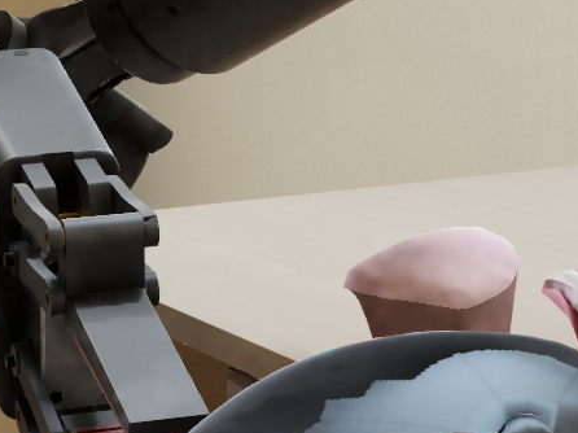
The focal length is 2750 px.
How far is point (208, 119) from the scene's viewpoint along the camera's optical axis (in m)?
2.717

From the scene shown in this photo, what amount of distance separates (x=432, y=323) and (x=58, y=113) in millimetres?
217

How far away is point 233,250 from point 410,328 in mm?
395

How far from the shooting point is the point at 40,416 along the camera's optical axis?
84.3 centimetres

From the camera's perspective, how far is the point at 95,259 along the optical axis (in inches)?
31.87

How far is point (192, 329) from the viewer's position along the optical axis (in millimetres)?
1244

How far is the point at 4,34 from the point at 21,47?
10mm

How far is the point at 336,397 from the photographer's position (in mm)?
633

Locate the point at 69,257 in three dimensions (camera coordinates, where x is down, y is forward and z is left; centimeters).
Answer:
(1.2, 80.7, 6.4)

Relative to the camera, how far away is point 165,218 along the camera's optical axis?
158.5 cm

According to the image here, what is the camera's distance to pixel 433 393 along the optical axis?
24.91 inches

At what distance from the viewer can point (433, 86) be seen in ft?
7.388

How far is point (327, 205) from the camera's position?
63.23 inches

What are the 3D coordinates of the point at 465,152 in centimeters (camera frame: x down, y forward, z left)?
(-5.2, 221.0, -14.2)

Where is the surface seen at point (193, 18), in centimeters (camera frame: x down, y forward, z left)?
(-7.0, 98.3, 3.4)
